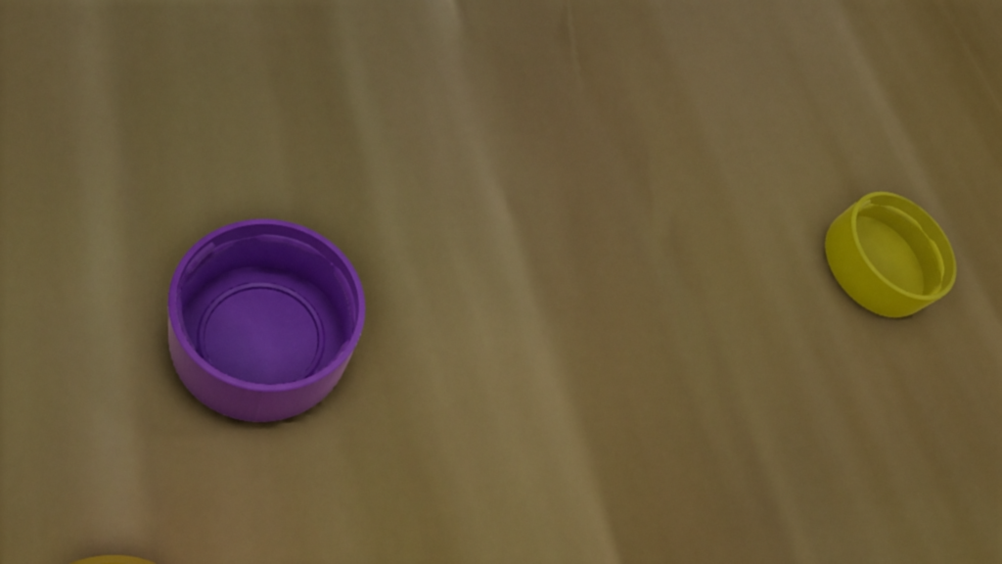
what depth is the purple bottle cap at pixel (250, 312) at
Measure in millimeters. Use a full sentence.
From the viewpoint of this photo, the purple bottle cap at pixel (250, 312) is 157 mm away.

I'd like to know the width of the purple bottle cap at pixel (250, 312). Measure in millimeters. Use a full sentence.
To fit around the purple bottle cap at pixel (250, 312), the fingers should spread 31 mm.

